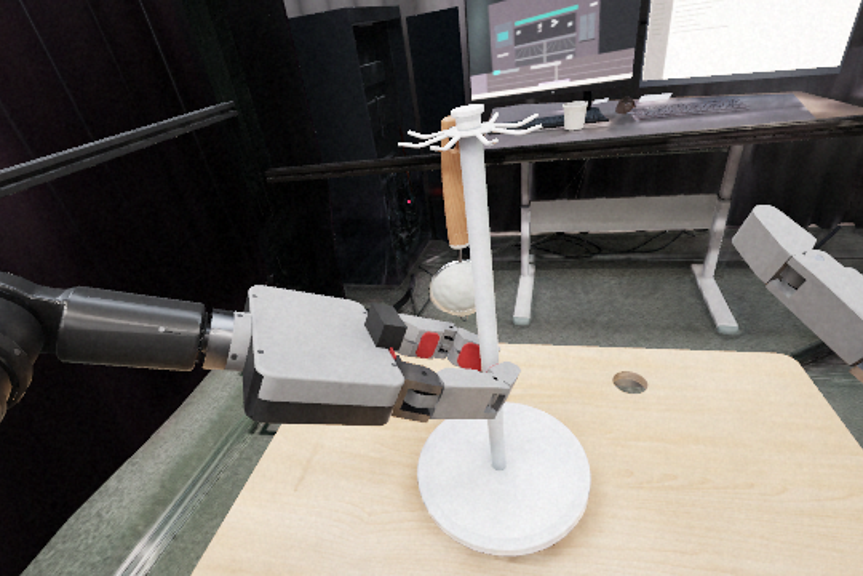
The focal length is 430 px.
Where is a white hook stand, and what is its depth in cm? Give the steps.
Pixel: (520, 487)
Endpoints: (423, 505), (586, 458)
Size in the image = sqrt((586 - 423)**2 + (505 - 458)**2) = 170 px
True size ~ 20.3 cm
Distance = focal length * true size / size in the image = 430 * 20.3 / 170 = 51.3 cm
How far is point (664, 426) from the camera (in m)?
0.610
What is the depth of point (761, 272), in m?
0.333
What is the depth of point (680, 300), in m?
1.822
